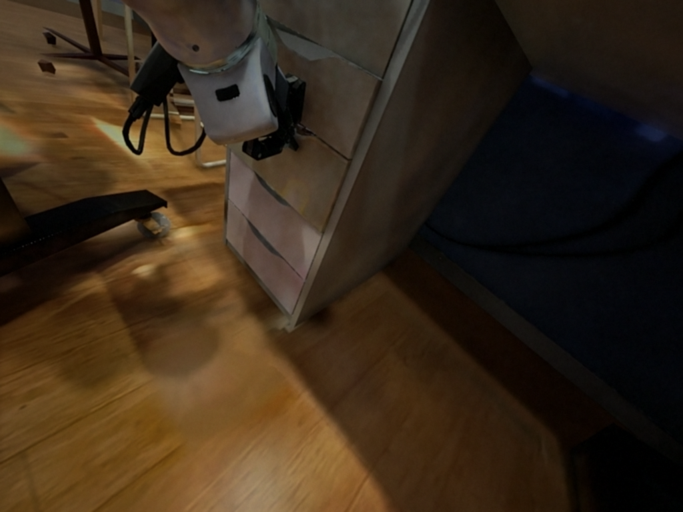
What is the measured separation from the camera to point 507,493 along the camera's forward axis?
57.5cm

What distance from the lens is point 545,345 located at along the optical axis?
36.52 inches

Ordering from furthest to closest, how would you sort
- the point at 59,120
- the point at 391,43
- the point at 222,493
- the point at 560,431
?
the point at 59,120, the point at 560,431, the point at 222,493, the point at 391,43

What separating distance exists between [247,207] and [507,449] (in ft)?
2.973

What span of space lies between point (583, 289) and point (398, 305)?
596 mm

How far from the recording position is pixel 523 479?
61.0 cm

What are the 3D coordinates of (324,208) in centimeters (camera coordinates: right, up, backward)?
(-2.9, 8.3, -43.4)

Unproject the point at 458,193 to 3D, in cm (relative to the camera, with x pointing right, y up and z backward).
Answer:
(45.4, 24.5, -97.3)

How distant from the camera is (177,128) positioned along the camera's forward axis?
1.205 metres

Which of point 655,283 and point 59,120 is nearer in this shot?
point 655,283

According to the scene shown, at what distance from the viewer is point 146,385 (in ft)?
1.586

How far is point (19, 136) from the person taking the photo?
2.684 ft

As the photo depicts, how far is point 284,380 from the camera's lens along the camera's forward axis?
0.577 meters

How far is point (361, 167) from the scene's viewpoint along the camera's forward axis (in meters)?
0.368

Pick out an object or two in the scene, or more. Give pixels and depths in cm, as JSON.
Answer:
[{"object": "black cables", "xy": [678, 223], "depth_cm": 64.3}, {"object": "lowest desk drawer", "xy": [287, 293], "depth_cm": 62.8}]

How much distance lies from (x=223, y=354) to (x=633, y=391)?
1265mm

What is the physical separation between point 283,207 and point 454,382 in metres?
0.689

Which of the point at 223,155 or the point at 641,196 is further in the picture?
the point at 223,155
